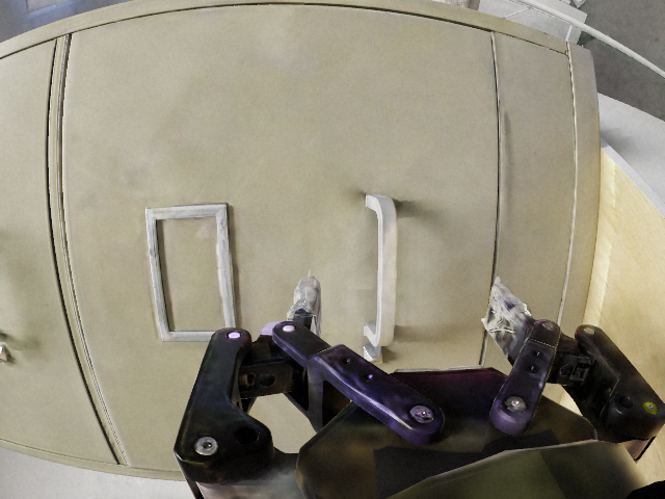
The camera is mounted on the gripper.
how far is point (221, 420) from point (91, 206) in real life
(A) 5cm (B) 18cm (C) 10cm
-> B
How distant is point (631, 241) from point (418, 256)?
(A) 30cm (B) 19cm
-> B
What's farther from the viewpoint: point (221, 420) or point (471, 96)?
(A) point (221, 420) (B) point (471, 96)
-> B
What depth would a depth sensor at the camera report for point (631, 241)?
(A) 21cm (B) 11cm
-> A
